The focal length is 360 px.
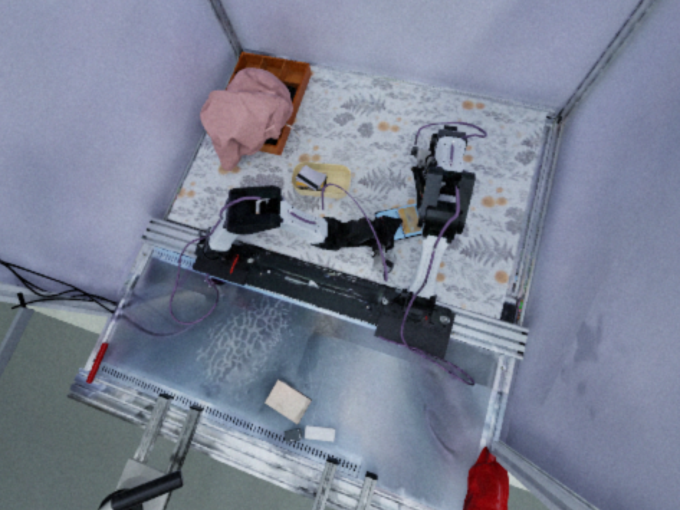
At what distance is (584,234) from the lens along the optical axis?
82.4 cm

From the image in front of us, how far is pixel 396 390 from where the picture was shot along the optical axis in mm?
980

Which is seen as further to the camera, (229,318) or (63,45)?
(229,318)

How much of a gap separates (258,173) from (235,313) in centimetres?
48.0

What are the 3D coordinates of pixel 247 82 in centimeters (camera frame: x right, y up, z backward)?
(-28.2, 52.8, -111.3)

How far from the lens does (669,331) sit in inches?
19.09

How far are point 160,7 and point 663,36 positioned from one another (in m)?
1.25

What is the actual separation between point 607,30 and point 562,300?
0.70 m

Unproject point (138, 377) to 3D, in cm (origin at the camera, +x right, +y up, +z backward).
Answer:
(-60.9, -37.1, -108.2)

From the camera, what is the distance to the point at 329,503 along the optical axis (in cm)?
92.5

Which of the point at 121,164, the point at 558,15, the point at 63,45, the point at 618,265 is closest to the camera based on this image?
the point at 618,265

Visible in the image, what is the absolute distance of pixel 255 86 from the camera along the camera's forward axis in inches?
43.83

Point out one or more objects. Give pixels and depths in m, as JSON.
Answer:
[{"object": "pale box", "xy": [279, 397], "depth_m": 0.990}, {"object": "white block", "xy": [315, 433], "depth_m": 0.964}, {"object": "pink cloth", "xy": [236, 108], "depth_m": 1.047}, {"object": "red bag", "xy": [495, 492], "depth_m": 0.822}]

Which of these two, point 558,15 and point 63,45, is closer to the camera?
point 63,45

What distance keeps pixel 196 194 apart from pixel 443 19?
936 millimetres

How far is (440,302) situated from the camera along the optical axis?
1.03 meters

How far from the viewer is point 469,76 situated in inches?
46.64

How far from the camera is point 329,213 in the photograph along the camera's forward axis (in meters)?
1.16
